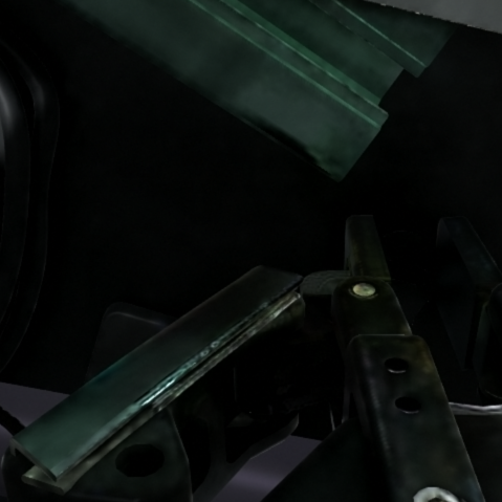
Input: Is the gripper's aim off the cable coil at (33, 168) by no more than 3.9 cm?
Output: No
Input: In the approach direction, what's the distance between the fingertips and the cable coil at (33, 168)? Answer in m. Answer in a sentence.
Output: In the pointing direction, the distance still to close between the jaws and the cable coil at (33, 168) is 0.005 m.
